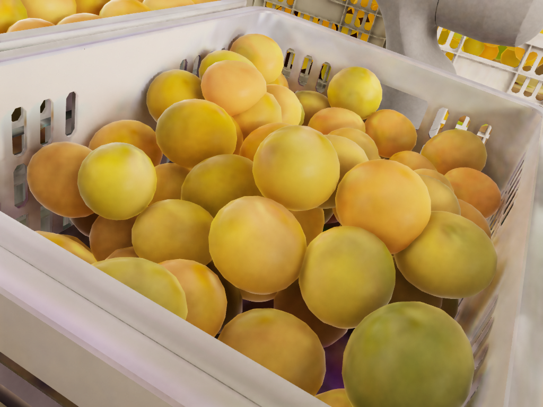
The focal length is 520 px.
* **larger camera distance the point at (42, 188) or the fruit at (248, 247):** The point at (42, 188)
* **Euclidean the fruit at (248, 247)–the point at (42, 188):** 16.0 cm
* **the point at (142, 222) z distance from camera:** 32.4 cm
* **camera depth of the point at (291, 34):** 61.2 cm
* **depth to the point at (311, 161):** 30.5 cm
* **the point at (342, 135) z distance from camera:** 49.3 cm
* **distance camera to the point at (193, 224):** 32.6 cm
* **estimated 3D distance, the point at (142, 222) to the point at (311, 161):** 11.0 cm
